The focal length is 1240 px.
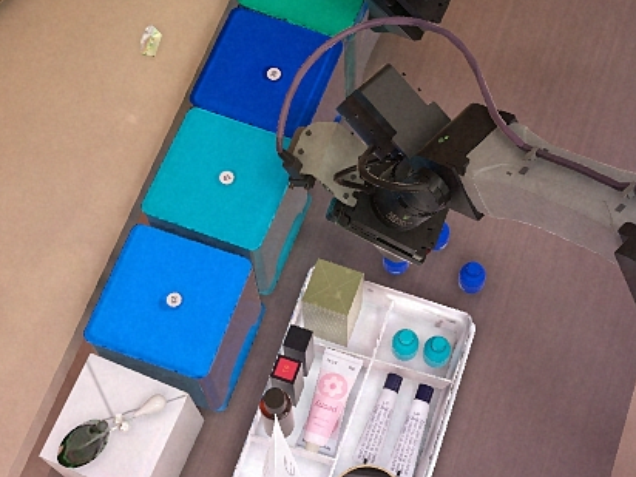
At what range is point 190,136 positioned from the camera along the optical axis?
1.194 meters

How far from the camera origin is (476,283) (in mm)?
1221

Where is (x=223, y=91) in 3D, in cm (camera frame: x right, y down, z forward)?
(-9.2, -14.3, 121.2)

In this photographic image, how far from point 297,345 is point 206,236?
132mm

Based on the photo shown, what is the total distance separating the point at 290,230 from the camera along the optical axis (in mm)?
1276

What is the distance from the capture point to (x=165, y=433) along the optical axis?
1.100 meters

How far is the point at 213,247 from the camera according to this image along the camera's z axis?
1149mm

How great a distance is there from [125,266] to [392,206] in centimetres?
25.4

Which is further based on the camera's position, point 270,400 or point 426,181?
point 270,400

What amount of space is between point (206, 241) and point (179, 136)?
0.107 meters

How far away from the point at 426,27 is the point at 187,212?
0.284m

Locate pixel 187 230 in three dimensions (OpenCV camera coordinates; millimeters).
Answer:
(-121, -7, 1163)

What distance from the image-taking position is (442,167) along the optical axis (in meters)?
0.945

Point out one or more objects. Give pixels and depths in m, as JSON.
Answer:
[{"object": "olive green box", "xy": [328, 303], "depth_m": 1.139}, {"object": "small white tube", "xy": [375, 437], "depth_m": 1.176}, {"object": "blue storage box", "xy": [179, 297], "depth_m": 1.130}, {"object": "white box", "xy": [152, 456], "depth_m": 1.092}]

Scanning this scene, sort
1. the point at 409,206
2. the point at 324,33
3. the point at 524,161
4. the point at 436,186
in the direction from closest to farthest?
1. the point at 524,161
2. the point at 436,186
3. the point at 409,206
4. the point at 324,33

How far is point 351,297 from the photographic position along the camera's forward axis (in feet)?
3.743

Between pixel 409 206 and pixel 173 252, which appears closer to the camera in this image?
pixel 409 206

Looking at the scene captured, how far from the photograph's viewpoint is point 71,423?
1106 millimetres
